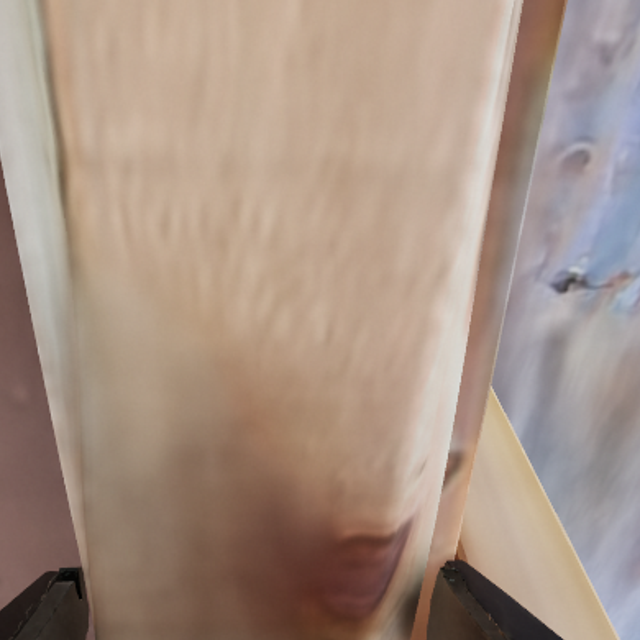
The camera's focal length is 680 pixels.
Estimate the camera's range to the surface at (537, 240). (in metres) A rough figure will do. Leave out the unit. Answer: 0.68
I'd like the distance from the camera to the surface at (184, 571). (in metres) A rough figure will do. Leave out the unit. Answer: 0.07
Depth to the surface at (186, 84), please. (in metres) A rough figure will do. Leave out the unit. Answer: 0.05
